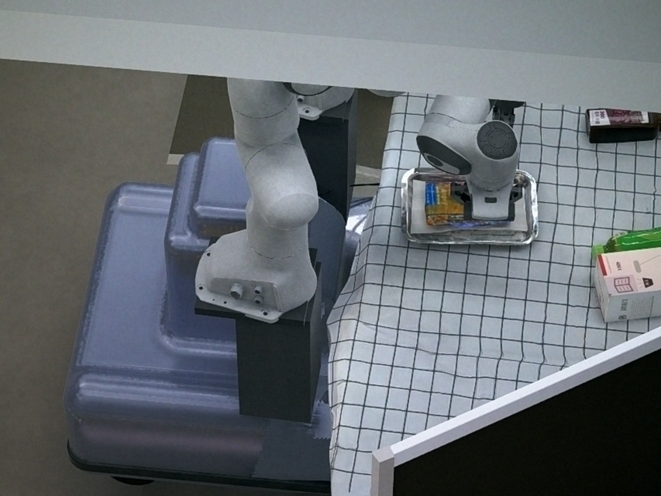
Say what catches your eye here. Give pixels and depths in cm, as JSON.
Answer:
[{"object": "white lamp box", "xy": [638, 277], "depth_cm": 421.4}, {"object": "white sheet", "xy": [417, 222], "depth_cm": 438.9}]

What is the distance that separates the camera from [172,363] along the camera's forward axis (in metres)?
4.628

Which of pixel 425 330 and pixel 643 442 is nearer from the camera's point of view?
pixel 643 442

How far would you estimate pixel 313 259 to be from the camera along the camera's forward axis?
4321mm

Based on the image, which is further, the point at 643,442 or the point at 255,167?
the point at 255,167

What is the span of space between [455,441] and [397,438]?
3.881ft

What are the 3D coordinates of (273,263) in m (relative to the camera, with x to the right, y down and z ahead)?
(-0.103, 0.027, 4.159)

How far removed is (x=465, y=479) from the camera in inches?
118.18

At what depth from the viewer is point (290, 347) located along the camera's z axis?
14.200 feet

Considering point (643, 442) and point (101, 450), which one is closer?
point (643, 442)

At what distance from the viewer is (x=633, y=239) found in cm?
429.3

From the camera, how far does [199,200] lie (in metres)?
4.394

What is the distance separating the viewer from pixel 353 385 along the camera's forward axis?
163.91 inches

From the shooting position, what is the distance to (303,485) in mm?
4691

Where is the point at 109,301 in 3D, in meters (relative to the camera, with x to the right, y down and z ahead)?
(-0.450, 0.108, 4.724)

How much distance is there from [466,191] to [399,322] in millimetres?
275

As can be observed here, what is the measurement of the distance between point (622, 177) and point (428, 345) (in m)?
0.556

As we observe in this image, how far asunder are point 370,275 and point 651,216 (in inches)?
21.83
